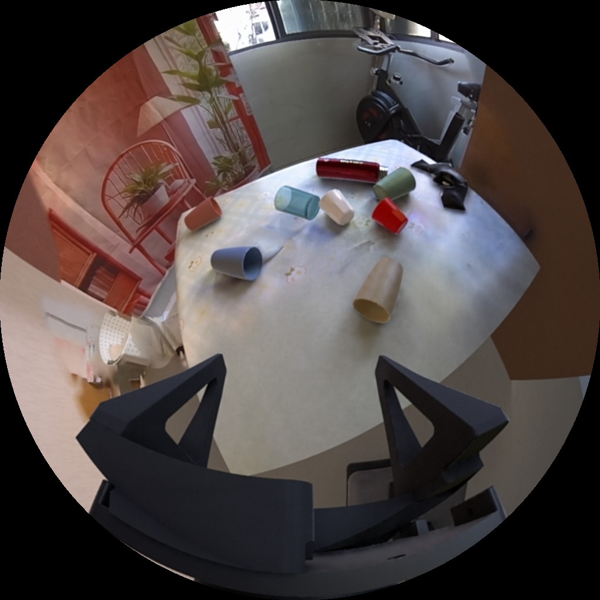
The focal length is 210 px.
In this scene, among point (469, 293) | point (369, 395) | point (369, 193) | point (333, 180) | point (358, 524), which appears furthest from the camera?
point (333, 180)

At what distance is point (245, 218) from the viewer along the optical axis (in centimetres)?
53.0

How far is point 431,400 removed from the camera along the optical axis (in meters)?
0.057

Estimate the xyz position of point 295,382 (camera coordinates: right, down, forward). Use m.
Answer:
(-0.009, 0.144, 0.342)

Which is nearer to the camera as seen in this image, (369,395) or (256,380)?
(369,395)

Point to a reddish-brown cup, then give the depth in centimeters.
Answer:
[206, 208], 50.4 centimeters

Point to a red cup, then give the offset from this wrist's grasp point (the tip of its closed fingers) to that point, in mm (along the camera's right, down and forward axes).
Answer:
(392, 222), offset (194, -199, 273)

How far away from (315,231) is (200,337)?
0.355 meters

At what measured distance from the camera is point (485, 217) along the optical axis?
0.388 meters

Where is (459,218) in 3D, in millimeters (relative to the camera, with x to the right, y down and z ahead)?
(420, -216, 404)

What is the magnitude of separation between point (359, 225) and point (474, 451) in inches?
18.59

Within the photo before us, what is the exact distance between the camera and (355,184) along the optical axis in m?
0.507

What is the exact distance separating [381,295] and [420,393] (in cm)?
25.5

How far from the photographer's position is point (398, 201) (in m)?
0.457

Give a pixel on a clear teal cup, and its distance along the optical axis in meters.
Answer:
(295, 197), 0.434 meters

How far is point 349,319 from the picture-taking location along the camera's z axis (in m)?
0.368

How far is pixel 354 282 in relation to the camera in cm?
39.4

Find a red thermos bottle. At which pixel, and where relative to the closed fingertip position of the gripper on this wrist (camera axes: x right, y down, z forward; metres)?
[347, 167], offset (0.127, -0.394, 0.356)

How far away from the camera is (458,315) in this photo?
1.057 ft

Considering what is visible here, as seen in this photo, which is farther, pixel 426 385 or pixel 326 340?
pixel 326 340

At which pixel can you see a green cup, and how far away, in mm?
(394, 187), 413 mm

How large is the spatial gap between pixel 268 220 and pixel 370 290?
1.100 ft

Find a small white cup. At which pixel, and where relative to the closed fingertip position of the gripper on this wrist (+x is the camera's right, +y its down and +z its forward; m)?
(331,201), offset (0.069, -0.255, 0.308)
